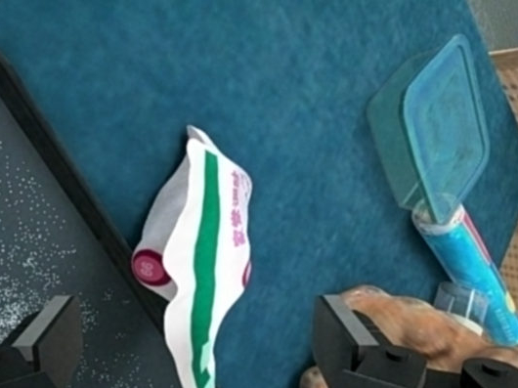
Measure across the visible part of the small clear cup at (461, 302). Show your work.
Actual size ≈ 3.4 cm
Endpoints: (457, 314), (468, 286)
Size in pixels = √((468 − 457)² + (314 − 286)²) = 30 px
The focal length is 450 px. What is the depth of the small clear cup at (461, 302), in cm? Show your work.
Depth = focal length × actual size ÷ size in pixels = 450 × 3.4 ÷ 30 = 51.0 cm
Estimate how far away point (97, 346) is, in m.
0.28
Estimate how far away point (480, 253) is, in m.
0.49
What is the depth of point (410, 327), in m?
0.37
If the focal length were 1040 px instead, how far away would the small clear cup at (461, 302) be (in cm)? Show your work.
Depth = focal length × actual size ÷ size in pixels = 1040 × 3.4 ÷ 30 = 117.9 cm
